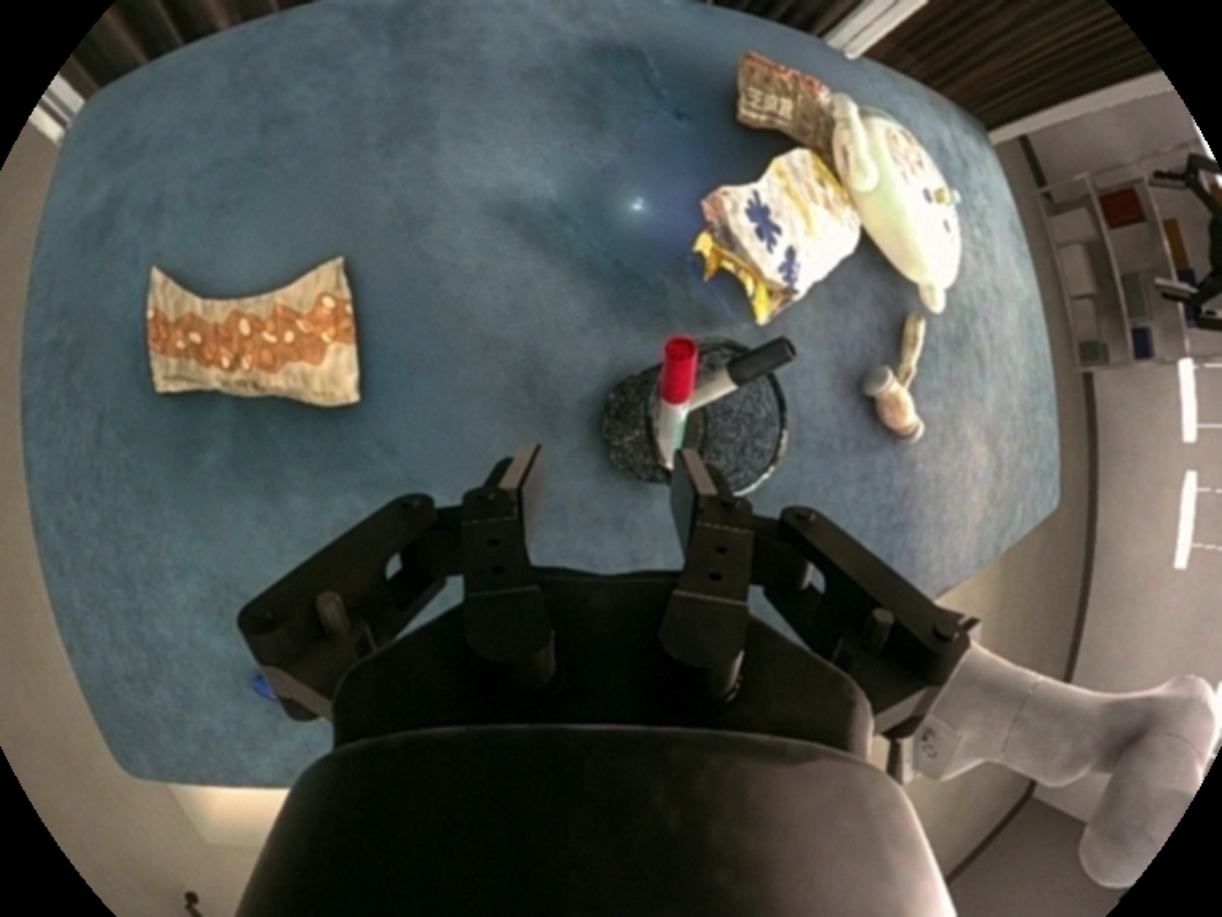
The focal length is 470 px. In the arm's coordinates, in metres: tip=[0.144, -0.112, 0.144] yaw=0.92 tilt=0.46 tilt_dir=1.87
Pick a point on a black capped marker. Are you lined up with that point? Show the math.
Black capped marker: at (716, 386)
Going straight down, the gripper lands at: (540, 462)
Error right in the image ≈ 0.083 m
Error up in the image ≈ 0.047 m
Image right, in the arm's axes = (cos(yaw), sin(yaw)) = (cos(0.92), sin(0.92)) = (0.606, 0.796)
Image up, in the arm's axes = (-sin(yaw), cos(yaw)) = (-0.796, 0.606)
Move = error right * image right + error up * image up = 0.083 * (0.606, 0.796) + 0.047 * (-0.796, 0.606) = (0.013, 0.095) m
New position = tip + move = (0.144, -0.112) + (0.013, 0.095) = (0.157, -0.017) m
Length of the move = sqrt(0.013^2 + 0.095^2) = 0.096 m
Lined up (within 0.02 m)? 0.096 >= 0.02, so no
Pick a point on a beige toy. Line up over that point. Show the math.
Beige toy: at (890, 409)
Going straight down, the gripper lands at: (540, 462)
Error right in the image ≈ 0.313 m
Error up in the image ≈ 0.057 m
Image right, in the arm's axes = (cos(yaw), sin(yaw)) = (cos(0.92), sin(0.92)) = (0.606, 0.796)
Image up, in the arm's axes = (-sin(yaw), cos(yaw)) = (-0.796, 0.606)
Move = error right * image right + error up * image up = 0.313 * (0.606, 0.796) + 0.057 * (-0.796, 0.606) = (0.144, 0.284) m
New position = tip + move = (0.144, -0.112) + (0.144, 0.284) = (0.288, 0.172) m
Length of the move = sqrt(0.144^2 + 0.284^2) = 0.318 m
Lined up already (within 0.02 m)? 0.318 >= 0.02, so no
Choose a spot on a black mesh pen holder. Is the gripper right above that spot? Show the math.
Black mesh pen holder: at (621, 400)
Going straight down, the gripper lands at: (540, 462)
Error right in the image ≈ 0.044 m
Error up in the image ≈ 0.041 m
Image right, in the arm's axes = (cos(yaw), sin(yaw)) = (cos(0.92), sin(0.92)) = (0.606, 0.796)
Image up, in the arm's axes = (-sin(yaw), cos(yaw)) = (-0.796, 0.606)
Move = error right * image right + error up * image up = 0.044 * (0.606, 0.796) + 0.041 * (-0.796, 0.606) = (-0.006, 0.060) m
New position = tip + move = (0.144, -0.112) + (-0.006, 0.060) = (0.138, -0.052) m
Length of the move = sqrt((-0.006)^2 + 0.060^2) = 0.060 m
Lined up (within 0.02 m)? 0.060 >= 0.02, so no
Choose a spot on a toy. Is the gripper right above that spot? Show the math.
Toy: at (880, 185)
Going straight down, the gripper lands at: (540, 462)
Error right in the image ≈ 0.274 m
Error up in the image ≈ 0.259 m
Image right, in the arm's axes = (cos(yaw), sin(yaw)) = (cos(0.92), sin(0.92)) = (0.606, 0.796)
Image up, in the arm's axes = (-sin(yaw), cos(yaw)) = (-0.796, 0.606)
Move = error right * image right + error up * image up = 0.274 * (0.606, 0.796) + 0.259 * (-0.796, 0.606) = (-0.040, 0.375) m
New position = tip + move = (0.144, -0.112) + (-0.040, 0.375) = (0.104, 0.263) m
Length of the move = sqrt((-0.040)^2 + 0.375^2) = 0.377 m
Lined up (within 0.02 m)? 0.377 >= 0.02, so no
